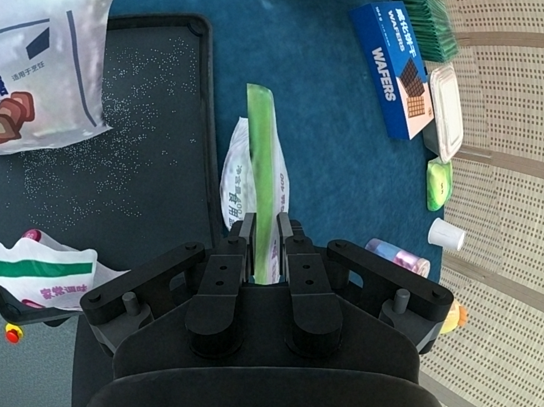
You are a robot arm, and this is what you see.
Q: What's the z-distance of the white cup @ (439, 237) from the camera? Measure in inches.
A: 21.6
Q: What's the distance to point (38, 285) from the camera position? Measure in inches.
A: 4.2
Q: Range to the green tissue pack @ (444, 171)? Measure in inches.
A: 18.4
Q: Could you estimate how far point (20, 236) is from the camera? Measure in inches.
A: 6.7
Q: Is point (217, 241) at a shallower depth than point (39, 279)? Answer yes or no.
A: No
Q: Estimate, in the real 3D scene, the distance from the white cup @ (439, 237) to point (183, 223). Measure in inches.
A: 23.1
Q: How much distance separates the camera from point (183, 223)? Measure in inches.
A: 10.2
